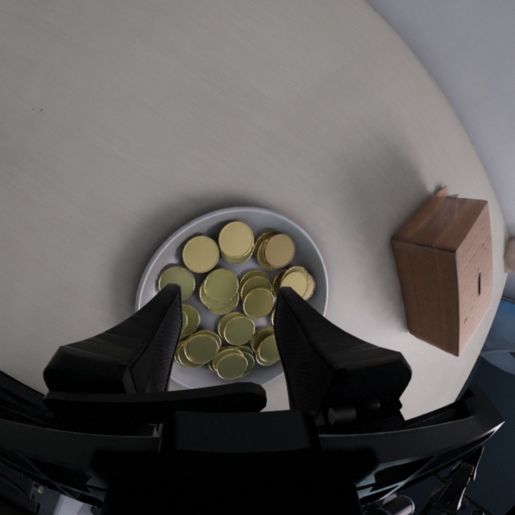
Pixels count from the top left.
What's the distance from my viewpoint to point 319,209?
29 cm

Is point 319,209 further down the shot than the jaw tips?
no

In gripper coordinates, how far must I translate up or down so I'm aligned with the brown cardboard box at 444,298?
down by 10 cm

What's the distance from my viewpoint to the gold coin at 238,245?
25 cm

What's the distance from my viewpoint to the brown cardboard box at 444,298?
27 cm

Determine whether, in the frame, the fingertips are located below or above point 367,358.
above

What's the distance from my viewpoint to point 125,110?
22 cm

